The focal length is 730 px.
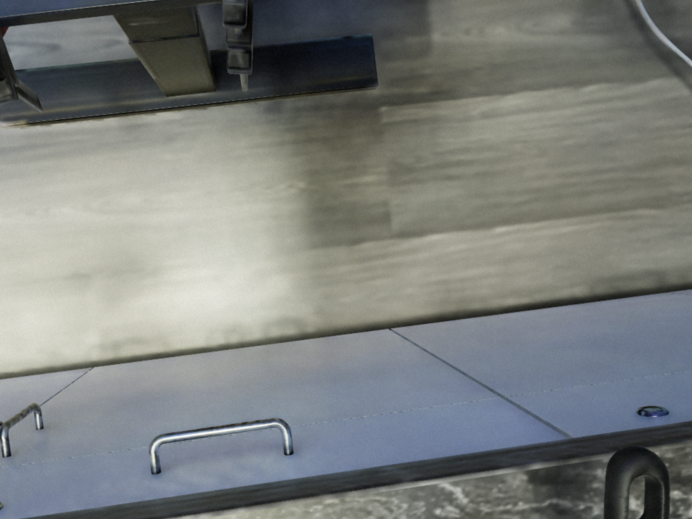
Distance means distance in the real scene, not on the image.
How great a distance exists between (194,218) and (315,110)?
284 mm

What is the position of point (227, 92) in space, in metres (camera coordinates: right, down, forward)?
(-0.196, -0.276, 1.213)

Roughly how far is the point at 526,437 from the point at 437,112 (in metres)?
0.88

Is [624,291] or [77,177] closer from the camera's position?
[77,177]

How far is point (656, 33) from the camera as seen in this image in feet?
4.12

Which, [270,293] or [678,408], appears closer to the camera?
[678,408]

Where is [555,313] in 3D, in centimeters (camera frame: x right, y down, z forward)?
(33.5, 8.6, 118.1)

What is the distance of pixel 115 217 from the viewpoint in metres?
1.25

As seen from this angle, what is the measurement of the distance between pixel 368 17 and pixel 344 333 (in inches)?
21.99

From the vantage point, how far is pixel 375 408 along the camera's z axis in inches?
26.29

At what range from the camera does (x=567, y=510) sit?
1.460 feet

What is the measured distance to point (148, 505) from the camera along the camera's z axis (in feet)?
1.45

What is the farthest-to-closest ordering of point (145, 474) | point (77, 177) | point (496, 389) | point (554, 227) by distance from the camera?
point (554, 227)
point (77, 177)
point (496, 389)
point (145, 474)

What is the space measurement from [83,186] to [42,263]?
150 mm

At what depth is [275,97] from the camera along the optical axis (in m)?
1.22

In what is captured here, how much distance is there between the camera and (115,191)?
4.116 feet

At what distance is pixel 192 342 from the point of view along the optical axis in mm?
1274

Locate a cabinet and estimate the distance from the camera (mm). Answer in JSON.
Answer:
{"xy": [306, 378], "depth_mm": 857}
